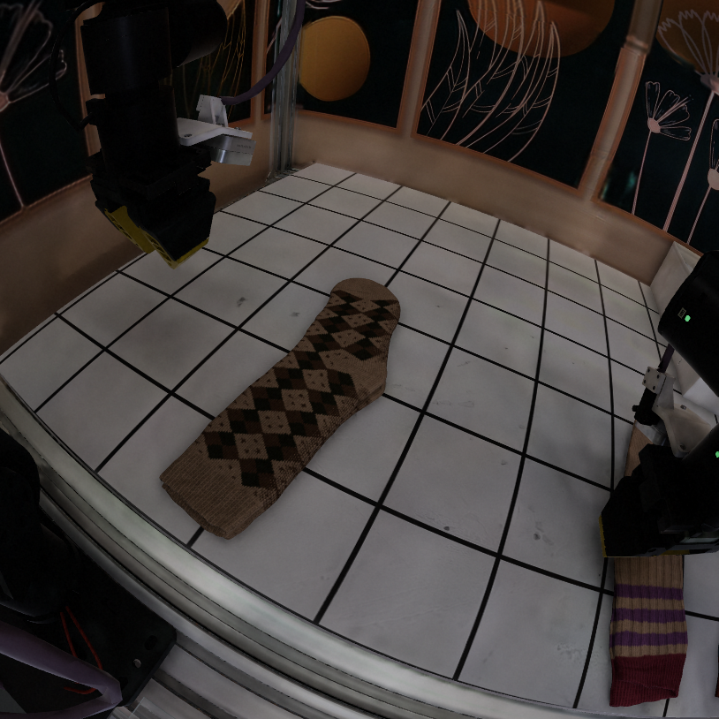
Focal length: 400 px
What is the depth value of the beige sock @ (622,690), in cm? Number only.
17.5
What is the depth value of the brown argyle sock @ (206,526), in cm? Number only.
24.4
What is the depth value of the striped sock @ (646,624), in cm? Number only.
20.7
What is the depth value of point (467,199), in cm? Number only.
69.0
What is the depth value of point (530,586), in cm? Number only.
24.4
